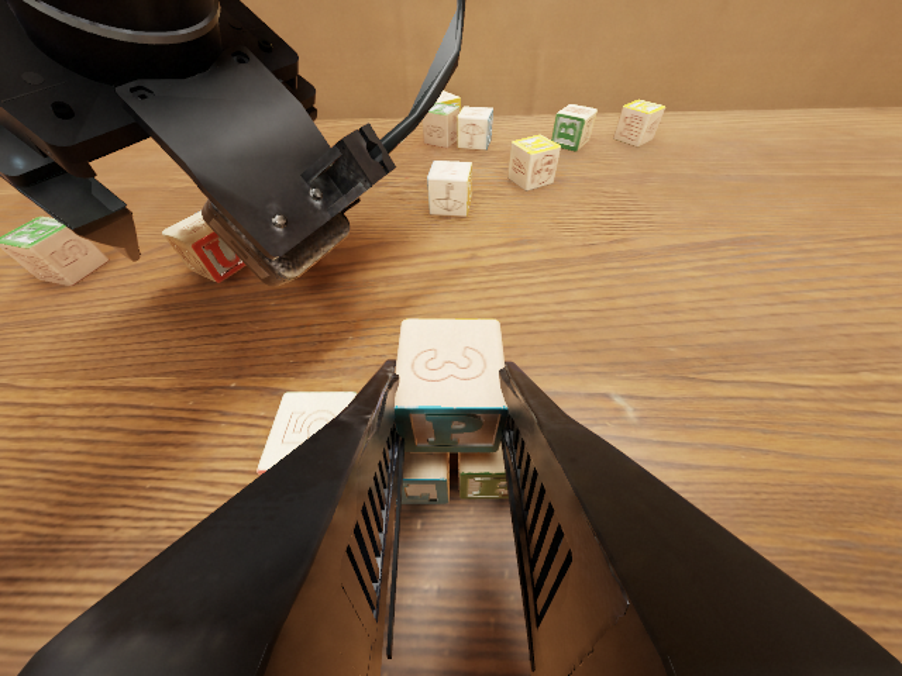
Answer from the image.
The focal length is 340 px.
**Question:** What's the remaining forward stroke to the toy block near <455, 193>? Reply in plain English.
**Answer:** Still 19.1 cm.

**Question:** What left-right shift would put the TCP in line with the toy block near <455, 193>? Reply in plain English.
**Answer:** I'd say 0.4 cm to the right.

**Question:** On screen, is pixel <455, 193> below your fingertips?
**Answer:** No.

